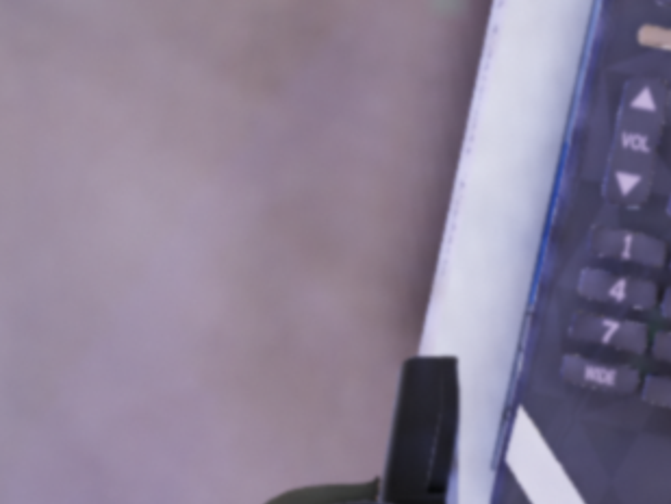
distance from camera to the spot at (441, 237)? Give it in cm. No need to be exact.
27 cm.
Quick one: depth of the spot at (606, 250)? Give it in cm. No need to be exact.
23 cm.
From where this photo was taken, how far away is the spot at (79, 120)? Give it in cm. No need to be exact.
27 cm.
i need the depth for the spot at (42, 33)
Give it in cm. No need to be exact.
27 cm.
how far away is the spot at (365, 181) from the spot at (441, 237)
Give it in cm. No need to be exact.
2 cm.
